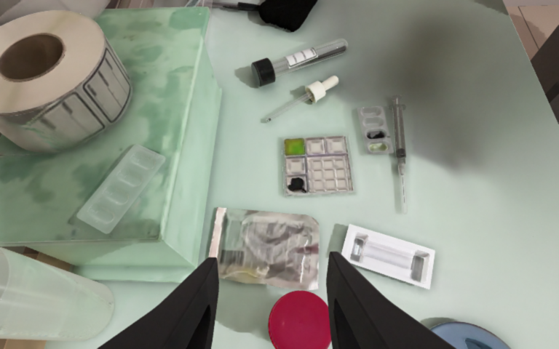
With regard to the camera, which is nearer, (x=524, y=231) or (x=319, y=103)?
(x=524, y=231)

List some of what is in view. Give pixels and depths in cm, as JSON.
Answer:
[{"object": "silver foil pouch", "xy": [293, 254], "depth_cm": 32.1}, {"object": "dropper", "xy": [314, 93], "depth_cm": 39.4}, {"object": "clear square palette tray", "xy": [308, 166], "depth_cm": 37.1}, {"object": "small blister tray", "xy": [380, 136], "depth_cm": 38.0}, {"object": "translucent cylinder", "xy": [29, 306], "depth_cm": 21.4}, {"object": "white plastic tray", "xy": [360, 239], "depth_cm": 32.9}]

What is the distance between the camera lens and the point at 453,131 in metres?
0.383

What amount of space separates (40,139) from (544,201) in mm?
451

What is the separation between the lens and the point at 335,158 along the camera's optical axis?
374 millimetres

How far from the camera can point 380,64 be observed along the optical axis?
438mm

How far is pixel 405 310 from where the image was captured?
0.978 feet

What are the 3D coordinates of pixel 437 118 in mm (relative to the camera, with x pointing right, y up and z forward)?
(186, 65, 393)

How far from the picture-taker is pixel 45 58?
0.264m

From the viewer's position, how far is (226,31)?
19.13 inches

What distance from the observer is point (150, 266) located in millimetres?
322

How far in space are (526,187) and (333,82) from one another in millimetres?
235

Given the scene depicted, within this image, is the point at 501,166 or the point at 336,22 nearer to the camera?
the point at 501,166

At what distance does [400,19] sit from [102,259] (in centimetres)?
48.0

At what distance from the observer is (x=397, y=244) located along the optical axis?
31.4 cm

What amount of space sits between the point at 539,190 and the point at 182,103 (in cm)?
36.1

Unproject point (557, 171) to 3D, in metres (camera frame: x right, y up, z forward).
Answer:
(0.294, 0.003, 0.353)
